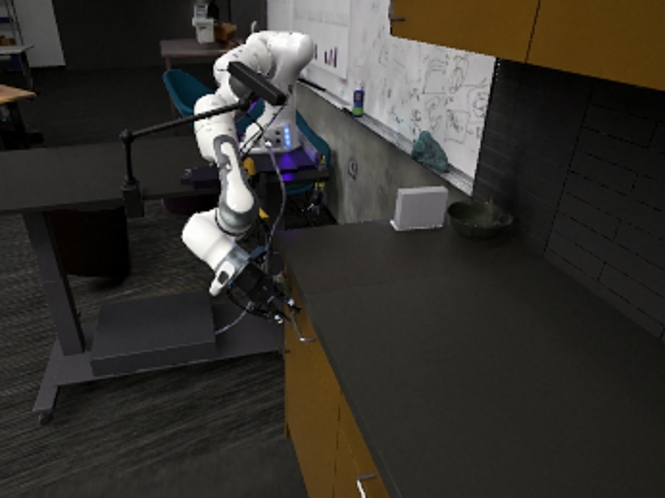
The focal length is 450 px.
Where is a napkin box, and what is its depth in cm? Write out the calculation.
Position in the image: (421, 200)
Opposite edges: (396, 208), (445, 208)
Apparent span = 445 - 396 = 49 px
Physical span ≈ 14.2 cm
Distance = focal length * physical span / apparent span = 450 * 14.2 / 49 = 130.4 cm
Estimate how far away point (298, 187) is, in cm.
274.5
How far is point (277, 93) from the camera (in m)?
1.037
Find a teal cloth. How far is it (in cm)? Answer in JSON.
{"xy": [429, 156], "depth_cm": 175.9}
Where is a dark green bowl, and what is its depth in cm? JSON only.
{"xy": [483, 214], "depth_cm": 127.6}
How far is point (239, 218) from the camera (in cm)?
106.5
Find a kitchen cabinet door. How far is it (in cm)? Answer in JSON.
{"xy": [302, 385], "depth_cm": 126.2}
